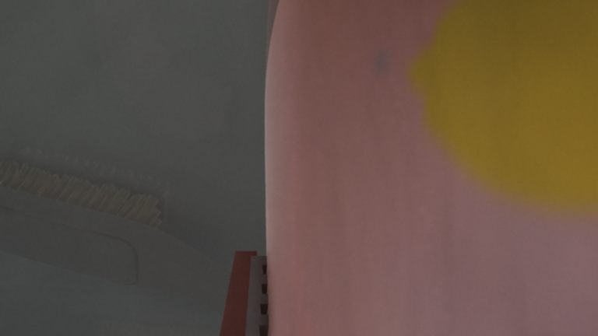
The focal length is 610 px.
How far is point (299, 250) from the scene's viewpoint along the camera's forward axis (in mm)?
81

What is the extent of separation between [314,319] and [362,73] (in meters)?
0.030

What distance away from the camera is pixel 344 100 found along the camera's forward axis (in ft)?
0.256

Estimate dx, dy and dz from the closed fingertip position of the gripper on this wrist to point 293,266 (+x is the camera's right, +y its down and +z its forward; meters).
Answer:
(0.001, -0.009, -0.030)

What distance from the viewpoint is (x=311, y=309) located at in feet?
0.241

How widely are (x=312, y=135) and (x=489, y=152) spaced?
2.8 cm

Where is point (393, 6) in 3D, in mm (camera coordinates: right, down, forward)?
(12, -20, 76)

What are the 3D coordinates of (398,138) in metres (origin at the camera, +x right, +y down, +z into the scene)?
(0.011, -0.003, 0.069)

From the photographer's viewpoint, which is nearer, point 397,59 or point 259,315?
point 397,59

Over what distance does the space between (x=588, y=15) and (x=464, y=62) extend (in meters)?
0.013

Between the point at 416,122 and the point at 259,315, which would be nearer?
the point at 416,122

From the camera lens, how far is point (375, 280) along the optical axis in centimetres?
6.4

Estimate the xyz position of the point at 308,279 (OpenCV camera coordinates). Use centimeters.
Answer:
(0.1, 1.4, 7.6)

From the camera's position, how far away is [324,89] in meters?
0.082

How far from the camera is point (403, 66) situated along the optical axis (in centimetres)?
7.2

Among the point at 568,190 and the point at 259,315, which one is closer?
the point at 568,190

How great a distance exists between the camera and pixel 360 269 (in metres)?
0.067

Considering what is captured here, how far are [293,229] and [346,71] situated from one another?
0.022 metres

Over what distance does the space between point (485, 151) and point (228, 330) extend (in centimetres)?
5.2

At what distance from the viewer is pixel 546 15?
63 mm

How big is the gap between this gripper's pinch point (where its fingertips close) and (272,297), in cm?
2.1

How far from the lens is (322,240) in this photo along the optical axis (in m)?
0.075
